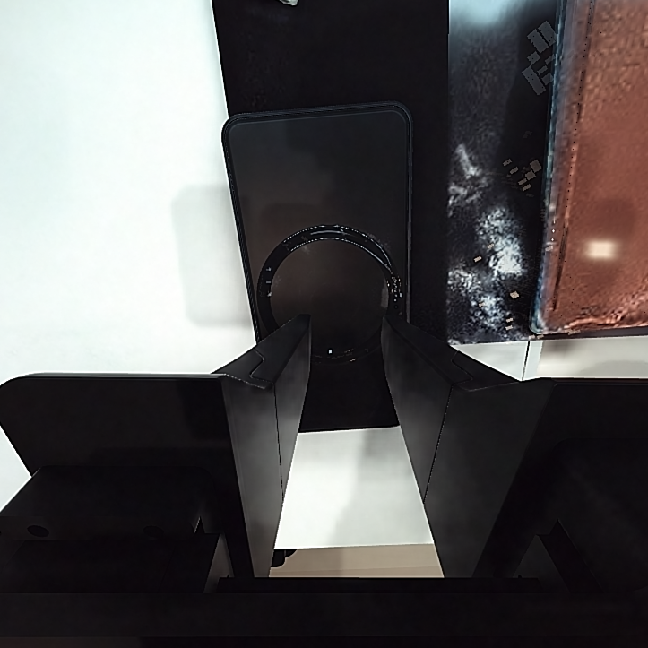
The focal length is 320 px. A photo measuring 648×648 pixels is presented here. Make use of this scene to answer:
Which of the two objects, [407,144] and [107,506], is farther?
[407,144]

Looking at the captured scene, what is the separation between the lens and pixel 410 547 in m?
1.315

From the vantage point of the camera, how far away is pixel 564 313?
0.148m

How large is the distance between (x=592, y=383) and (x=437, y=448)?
0.125ft

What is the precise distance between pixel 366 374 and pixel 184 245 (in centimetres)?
10.4

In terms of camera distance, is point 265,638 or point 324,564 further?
point 324,564

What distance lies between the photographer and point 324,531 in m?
0.219

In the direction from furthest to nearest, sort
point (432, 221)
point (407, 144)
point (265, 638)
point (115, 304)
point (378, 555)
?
point (378, 555) → point (115, 304) → point (432, 221) → point (407, 144) → point (265, 638)

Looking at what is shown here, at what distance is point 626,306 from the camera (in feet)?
0.479

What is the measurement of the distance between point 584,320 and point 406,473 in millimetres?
129

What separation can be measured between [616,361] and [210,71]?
239 millimetres

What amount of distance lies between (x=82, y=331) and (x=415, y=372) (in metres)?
0.172

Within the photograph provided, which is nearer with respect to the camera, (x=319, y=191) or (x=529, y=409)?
(x=529, y=409)

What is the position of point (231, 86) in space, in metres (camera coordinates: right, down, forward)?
(-0.036, -0.092, 0.125)

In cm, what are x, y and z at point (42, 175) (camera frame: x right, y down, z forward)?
(-12.3, -6.5, 14.2)

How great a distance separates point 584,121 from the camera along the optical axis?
0.121 metres

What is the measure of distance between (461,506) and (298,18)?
0.528 feet

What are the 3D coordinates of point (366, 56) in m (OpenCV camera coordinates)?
(0.016, -0.101, 0.121)

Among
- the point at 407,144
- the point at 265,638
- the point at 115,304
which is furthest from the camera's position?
the point at 115,304

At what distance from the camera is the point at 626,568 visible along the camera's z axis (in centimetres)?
3.2

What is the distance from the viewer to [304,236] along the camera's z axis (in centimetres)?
12.7

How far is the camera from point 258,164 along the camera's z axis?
0.388ft

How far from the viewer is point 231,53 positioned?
0.397 feet
